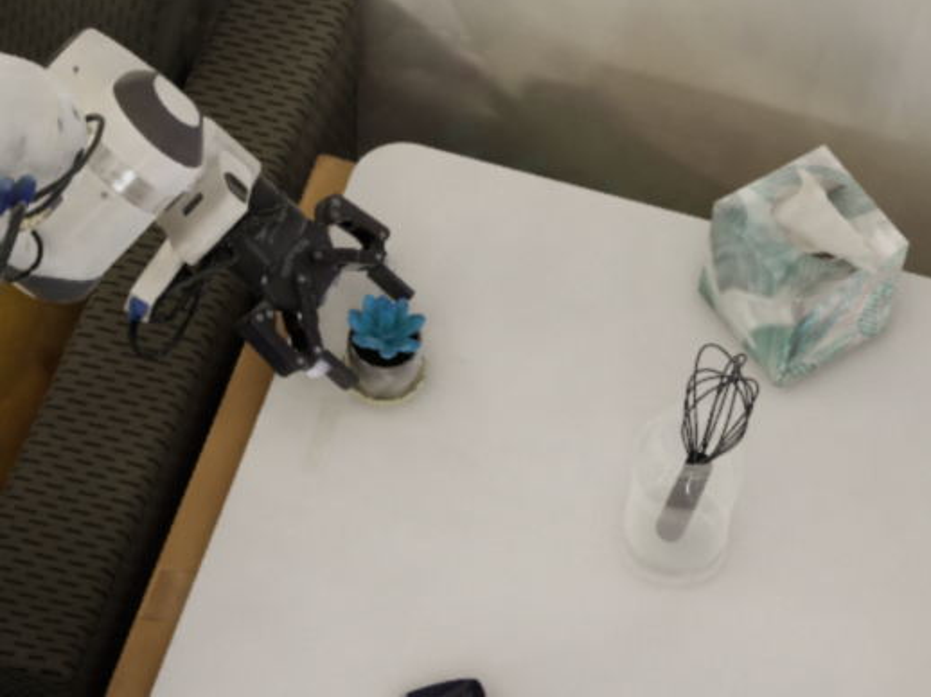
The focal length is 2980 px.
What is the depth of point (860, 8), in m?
2.553
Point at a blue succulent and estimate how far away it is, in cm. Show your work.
Position in the image: (383, 369)
Edges: (381, 395), (387, 298)
Size in the image = √((387 − 381)² + (395 − 298)²) = 97 px
Real size ≈ 8.0 cm
Depth = focal length × real size ÷ size in the image = 2980 × 8.0 ÷ 97 = 245.8 cm
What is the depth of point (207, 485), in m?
2.386
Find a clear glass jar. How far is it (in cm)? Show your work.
Position in the image: (676, 550)
Edges: (630, 485), (733, 504)
Size in the image = √((733 − 630)² + (504 − 485)²) = 105 px
Real size ≈ 7.7 cm
Depth = focal length × real size ÷ size in the image = 2980 × 7.7 ÷ 105 = 218.5 cm
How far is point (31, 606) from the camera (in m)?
2.329
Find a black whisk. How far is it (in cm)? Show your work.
Position in the image: (718, 449)
Edges: (684, 398), (747, 419)
Size in the image = √((747 − 684)² + (419 − 398)²) = 66 px
Real size ≈ 4.9 cm
Depth = focal length × real size ÷ size in the image = 2980 × 4.9 ÷ 66 = 221.2 cm
